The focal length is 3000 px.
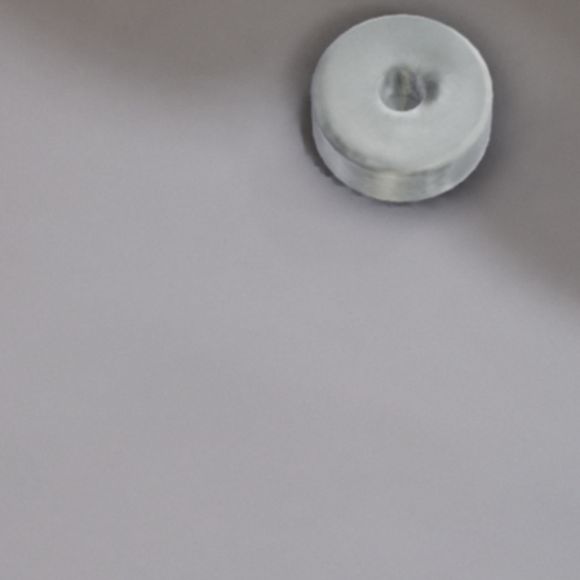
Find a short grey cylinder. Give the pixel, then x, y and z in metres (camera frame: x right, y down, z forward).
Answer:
(419, 101), at (0.018, -0.026, 0.410)

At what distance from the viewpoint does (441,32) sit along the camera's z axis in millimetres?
407

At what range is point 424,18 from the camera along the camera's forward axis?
1.341ft

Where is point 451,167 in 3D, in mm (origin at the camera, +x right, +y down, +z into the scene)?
(22, -16, 401)

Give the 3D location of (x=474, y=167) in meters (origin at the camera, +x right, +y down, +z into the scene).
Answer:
(0.025, -0.017, 0.408)

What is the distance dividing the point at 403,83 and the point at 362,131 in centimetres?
1.2

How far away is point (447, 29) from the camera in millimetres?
408

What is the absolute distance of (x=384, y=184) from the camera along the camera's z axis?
0.40 meters

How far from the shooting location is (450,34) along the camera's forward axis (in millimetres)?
407

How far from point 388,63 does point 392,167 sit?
16 mm

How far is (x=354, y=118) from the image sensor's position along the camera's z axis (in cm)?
40.2

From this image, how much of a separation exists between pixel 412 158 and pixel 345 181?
1.2 cm

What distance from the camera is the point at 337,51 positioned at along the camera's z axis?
406 millimetres

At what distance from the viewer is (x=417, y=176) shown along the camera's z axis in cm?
40.0

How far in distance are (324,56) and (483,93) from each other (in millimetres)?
22
